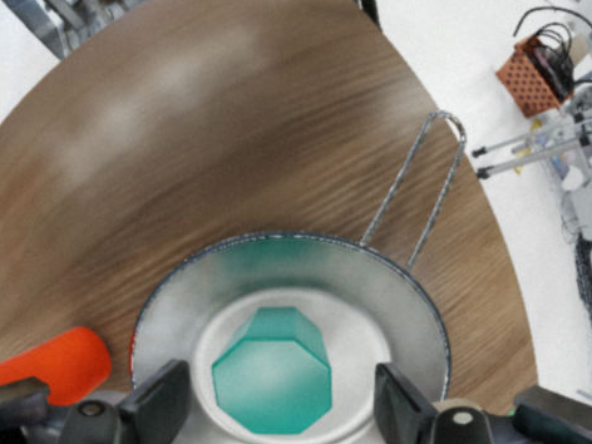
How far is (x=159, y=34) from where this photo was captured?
127mm

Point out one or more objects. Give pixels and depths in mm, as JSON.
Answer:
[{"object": "green block", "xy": [271, 363], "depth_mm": 74}, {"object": "cable basket", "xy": [551, 78], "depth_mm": 611}]

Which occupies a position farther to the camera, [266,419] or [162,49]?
[162,49]

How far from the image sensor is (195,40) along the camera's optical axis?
12.6 centimetres

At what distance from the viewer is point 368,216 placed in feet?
0.393

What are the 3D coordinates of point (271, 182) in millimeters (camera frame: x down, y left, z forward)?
(-17, 11, 121)

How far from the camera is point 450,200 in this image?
0.120 meters

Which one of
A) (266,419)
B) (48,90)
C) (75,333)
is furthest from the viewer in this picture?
(48,90)

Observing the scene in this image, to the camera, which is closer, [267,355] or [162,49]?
[267,355]

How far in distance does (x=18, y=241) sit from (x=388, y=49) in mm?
264

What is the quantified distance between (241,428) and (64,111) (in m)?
0.216

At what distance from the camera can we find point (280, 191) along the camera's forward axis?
120mm

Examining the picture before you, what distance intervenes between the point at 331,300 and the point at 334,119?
0.271 ft

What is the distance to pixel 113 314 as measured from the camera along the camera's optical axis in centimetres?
11.6

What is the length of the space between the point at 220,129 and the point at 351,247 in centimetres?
8.2

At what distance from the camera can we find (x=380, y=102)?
0.124 metres

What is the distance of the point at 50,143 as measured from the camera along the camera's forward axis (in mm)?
122

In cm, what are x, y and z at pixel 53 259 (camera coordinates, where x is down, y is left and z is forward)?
(2.3, 14.4, 11.7)
